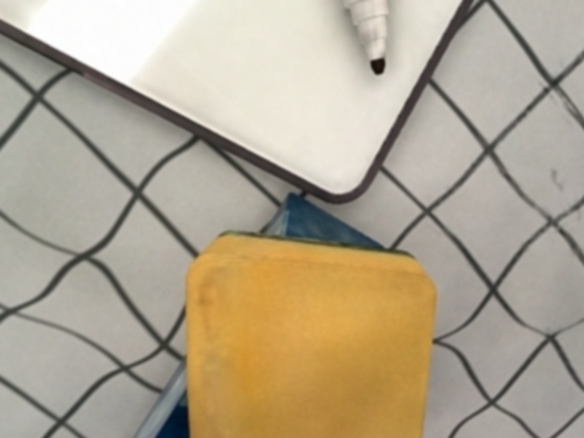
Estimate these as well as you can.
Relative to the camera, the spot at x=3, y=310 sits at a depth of 201 mm.
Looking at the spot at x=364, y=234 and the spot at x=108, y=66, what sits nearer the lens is the spot at x=108, y=66.
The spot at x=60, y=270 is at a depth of 201 mm.
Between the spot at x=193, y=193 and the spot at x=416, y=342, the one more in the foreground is the spot at x=416, y=342.
